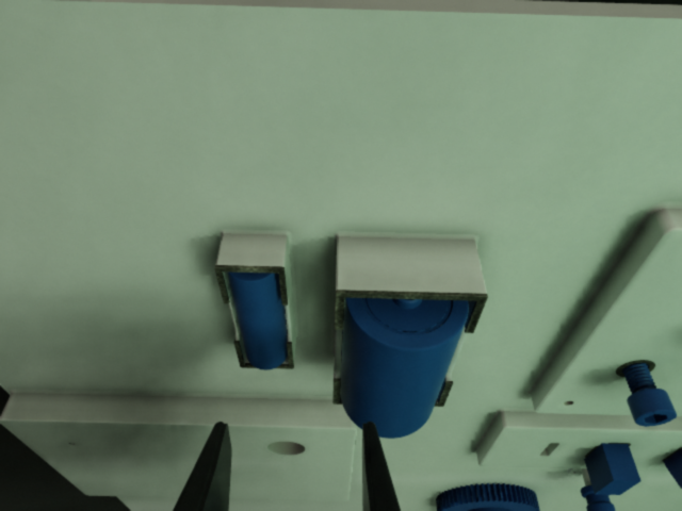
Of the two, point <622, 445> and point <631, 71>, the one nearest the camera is point <631, 71>.
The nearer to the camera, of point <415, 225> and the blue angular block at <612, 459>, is point <415, 225>.
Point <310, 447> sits 23.1 cm from the camera.
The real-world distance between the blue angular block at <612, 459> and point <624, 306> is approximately 11.4 cm.
